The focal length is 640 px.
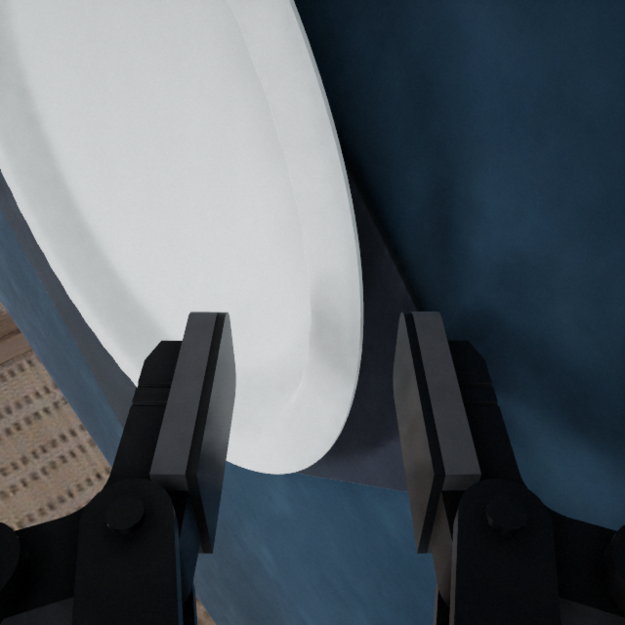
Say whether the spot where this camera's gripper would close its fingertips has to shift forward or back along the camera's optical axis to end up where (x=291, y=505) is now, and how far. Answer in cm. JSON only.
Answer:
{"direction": "forward", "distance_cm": 12.0}

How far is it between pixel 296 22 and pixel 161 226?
0.12 metres

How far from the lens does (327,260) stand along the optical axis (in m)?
0.11

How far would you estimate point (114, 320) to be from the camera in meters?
0.25

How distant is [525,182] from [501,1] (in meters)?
0.03

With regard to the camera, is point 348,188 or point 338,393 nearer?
point 348,188

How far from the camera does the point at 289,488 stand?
234mm

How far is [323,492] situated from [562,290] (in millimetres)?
131

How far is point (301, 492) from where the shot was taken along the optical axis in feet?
0.74

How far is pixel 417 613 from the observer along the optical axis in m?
0.20

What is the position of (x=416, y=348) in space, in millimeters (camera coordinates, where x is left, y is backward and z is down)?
(-18, -108, 6)

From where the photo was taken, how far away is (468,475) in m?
0.09

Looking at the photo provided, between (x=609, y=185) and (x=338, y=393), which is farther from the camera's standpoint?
(x=338, y=393)

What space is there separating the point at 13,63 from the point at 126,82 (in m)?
0.08

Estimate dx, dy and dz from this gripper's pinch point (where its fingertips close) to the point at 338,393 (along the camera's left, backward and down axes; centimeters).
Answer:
(-0.5, -1.2, 0.6)

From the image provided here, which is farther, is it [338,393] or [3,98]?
[3,98]

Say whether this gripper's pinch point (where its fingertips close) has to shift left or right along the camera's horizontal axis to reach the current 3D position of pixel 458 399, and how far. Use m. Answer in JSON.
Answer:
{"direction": "right", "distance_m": 0.022}

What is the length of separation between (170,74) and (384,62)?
67mm

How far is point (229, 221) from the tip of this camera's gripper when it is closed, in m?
0.06

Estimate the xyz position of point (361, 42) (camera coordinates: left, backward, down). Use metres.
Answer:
(-0.009, -0.112, -0.048)

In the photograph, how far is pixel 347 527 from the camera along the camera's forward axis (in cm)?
21.1

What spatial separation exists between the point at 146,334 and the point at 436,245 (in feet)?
0.50

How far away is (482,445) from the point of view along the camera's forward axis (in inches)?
3.84

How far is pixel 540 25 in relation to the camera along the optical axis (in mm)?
87

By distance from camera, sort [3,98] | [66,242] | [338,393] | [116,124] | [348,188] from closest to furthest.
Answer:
[348,188] < [338,393] < [116,124] < [3,98] < [66,242]

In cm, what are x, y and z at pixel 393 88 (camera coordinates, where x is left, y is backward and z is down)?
(-1.4, -11.2, -3.9)

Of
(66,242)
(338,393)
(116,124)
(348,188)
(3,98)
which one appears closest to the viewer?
(348,188)
